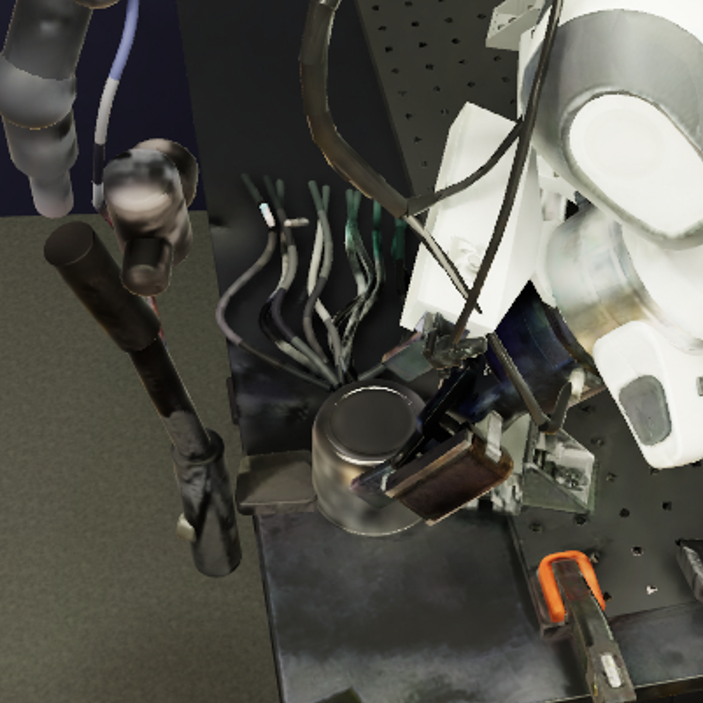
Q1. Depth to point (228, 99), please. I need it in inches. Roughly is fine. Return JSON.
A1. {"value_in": 42}

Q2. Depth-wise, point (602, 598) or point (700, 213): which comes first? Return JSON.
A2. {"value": "point (700, 213)"}

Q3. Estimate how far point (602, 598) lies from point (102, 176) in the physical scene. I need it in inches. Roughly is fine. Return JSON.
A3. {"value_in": 14}

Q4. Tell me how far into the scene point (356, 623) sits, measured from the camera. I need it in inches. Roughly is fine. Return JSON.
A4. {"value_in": 31}

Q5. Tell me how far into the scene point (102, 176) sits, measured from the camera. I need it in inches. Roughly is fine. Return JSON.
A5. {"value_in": 24}

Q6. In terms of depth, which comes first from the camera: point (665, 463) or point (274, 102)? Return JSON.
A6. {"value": "point (665, 463)"}

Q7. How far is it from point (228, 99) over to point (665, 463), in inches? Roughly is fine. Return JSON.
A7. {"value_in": 21}

